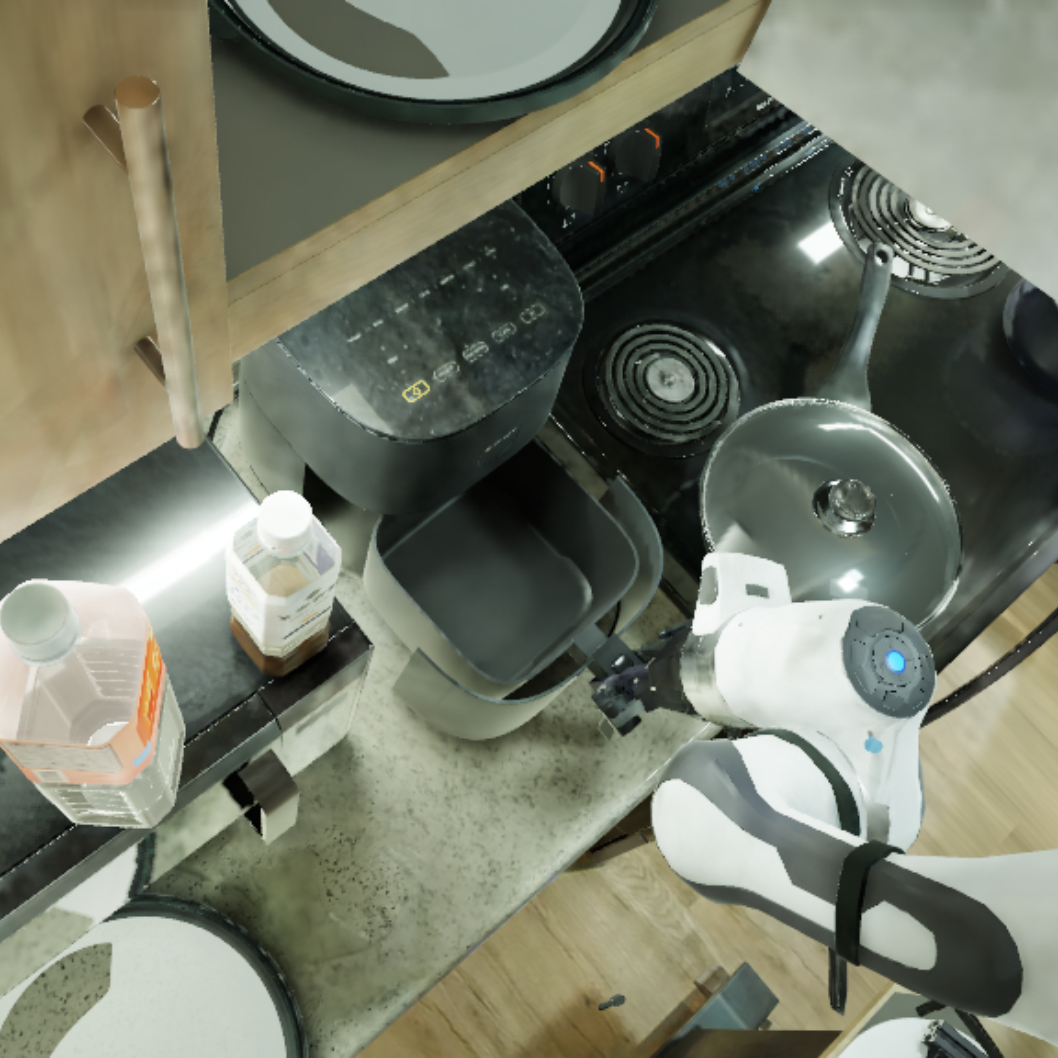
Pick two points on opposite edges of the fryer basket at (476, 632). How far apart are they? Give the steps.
Actual size ≈ 26.4 cm
Opposite edges: (404, 643), (651, 519)
Size in pixels = √((651 - 404)² + (643 - 519)²) = 276 px
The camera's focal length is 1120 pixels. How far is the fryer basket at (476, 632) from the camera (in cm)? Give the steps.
Depth = focal length × actual size / size in pixels = 1120 × 26.4 / 276 = 107.1 cm
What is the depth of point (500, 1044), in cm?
178.4
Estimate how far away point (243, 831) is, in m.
1.034
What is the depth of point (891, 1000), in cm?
111.1
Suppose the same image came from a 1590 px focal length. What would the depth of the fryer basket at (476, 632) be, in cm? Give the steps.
Depth = focal length × actual size / size in pixels = 1590 × 26.4 / 276 = 152.1 cm
